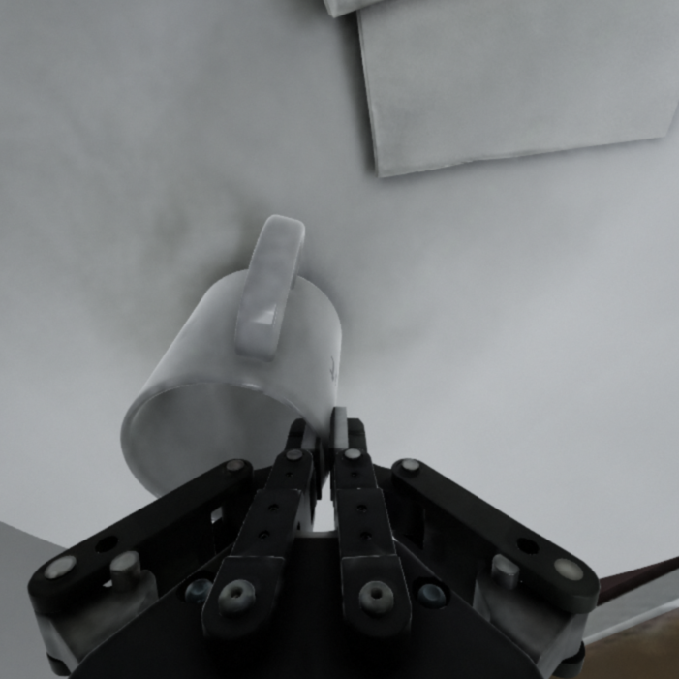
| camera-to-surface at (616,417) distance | 11 inches. |
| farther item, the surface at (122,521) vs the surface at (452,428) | The surface at (452,428). |
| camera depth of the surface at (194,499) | 4 inches. |
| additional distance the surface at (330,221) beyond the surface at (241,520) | 3 inches. |
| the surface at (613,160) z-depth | 7 inches. |
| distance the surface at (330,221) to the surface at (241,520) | 6 inches. |
